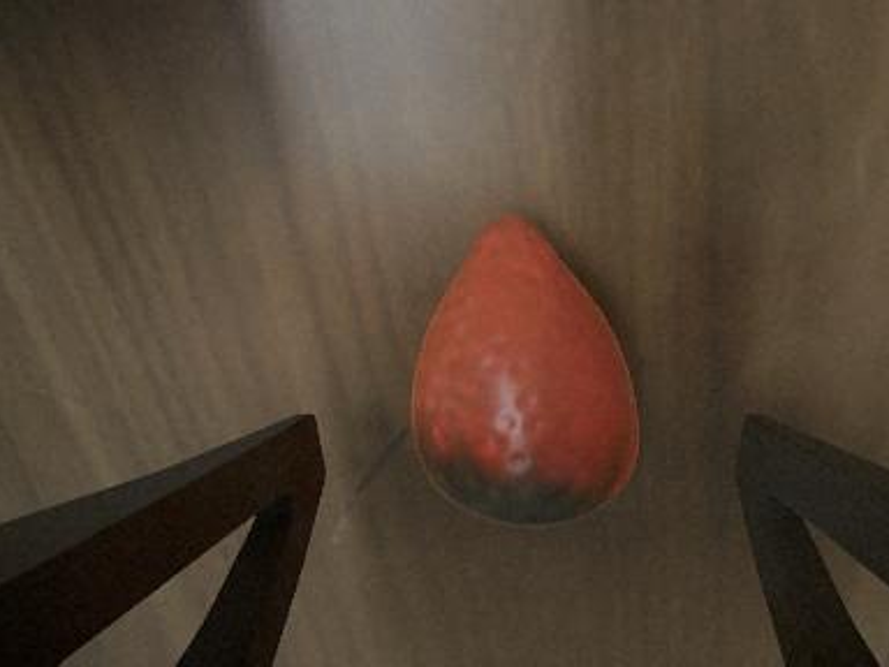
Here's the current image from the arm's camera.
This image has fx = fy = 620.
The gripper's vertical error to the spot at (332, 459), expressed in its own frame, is 1.8 cm down.
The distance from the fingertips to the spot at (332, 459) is 5.0 cm.
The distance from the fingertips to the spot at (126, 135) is 8.8 cm.
